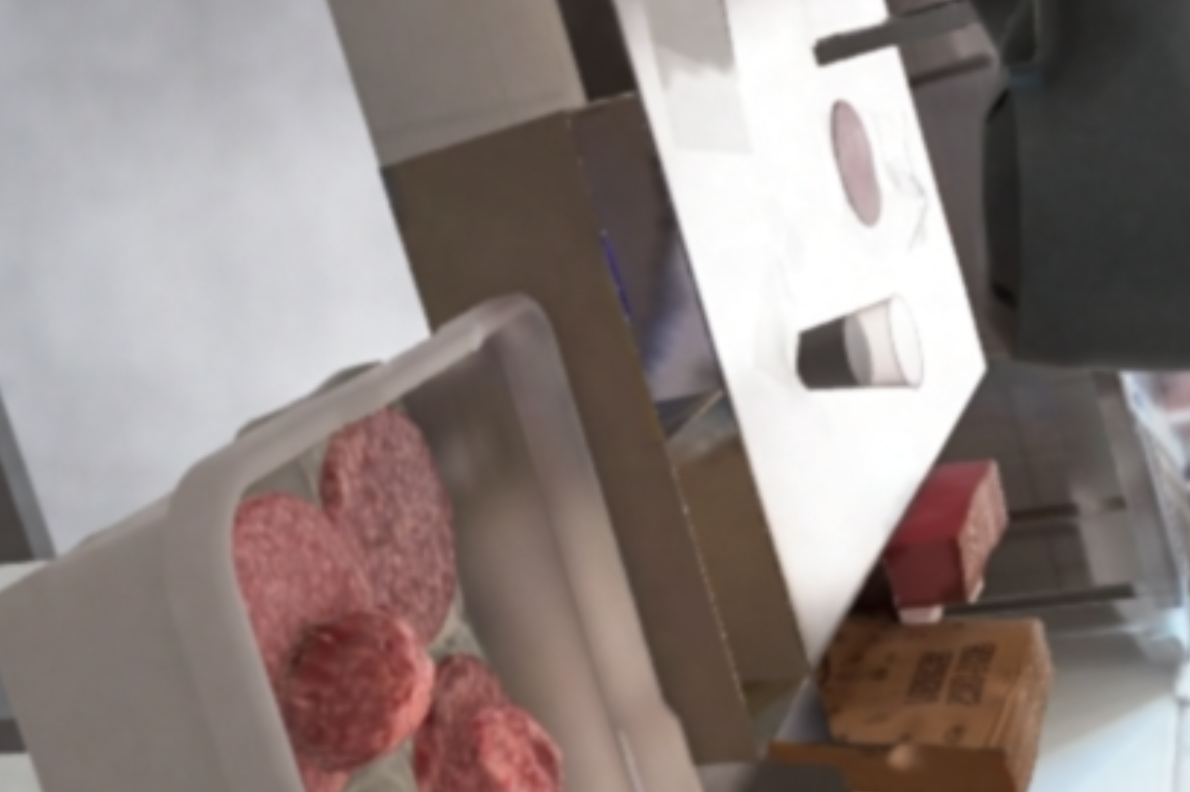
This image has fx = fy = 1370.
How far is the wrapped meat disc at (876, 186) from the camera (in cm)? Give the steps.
Actual size ≈ 14.4 cm
Opposite edges: (855, 108), (896, 259)
Apparent size = √((896 - 855)² + (259 - 108)²) = 156 px
Depth = focal length · actual size / apparent size = 1370 · 14.4 / 156 = 126.5 cm
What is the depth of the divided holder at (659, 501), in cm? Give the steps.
Actual size ≈ 40.5 cm
Opposite edges: (505, 128), (701, 765)
Apparent size = √((701 - 505)² + (765 - 128)²) = 666 px
Depth = focal length · actual size / apparent size = 1370 · 40.5 / 666 = 83.3 cm
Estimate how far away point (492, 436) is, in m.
0.820
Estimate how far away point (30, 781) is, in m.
0.534
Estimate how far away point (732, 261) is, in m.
0.954
